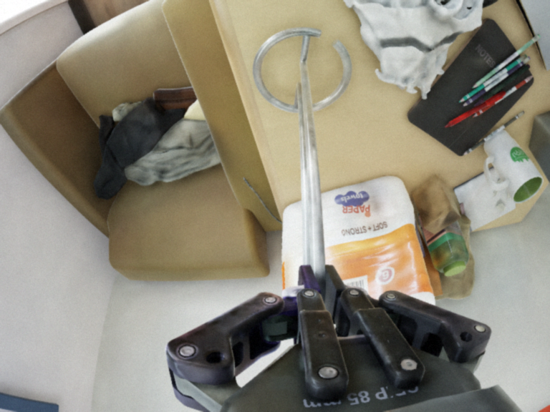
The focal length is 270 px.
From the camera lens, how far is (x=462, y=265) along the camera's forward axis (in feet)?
1.67

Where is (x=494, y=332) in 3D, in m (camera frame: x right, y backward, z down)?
(0.654, -0.541, 0.377)

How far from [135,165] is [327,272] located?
0.85m

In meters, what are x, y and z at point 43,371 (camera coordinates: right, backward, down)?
(-0.724, -0.490, 0.518)

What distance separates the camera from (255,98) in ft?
1.37

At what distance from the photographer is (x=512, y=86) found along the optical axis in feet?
1.07

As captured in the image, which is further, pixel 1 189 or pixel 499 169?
pixel 1 189

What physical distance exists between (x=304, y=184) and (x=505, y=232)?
0.95 metres

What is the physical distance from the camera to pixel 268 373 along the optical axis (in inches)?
2.76

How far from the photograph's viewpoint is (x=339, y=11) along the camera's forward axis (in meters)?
0.30

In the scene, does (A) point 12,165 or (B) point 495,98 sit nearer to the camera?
(B) point 495,98

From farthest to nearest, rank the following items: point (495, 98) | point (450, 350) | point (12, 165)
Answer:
point (12, 165) > point (495, 98) > point (450, 350)

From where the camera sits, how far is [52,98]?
24.14 inches

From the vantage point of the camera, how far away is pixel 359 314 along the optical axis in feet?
0.31

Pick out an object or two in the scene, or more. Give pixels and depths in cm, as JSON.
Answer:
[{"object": "dark cloth", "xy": [141, 123], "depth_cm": 69.5}, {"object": "steel paper towel holder", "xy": [317, 246], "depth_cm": 16.4}, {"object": "light green pen", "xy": [494, 71], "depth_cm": 30.7}]

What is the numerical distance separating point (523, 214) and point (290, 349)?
3.535ft

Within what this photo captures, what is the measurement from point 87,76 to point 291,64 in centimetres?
69.7

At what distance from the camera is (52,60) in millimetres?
643
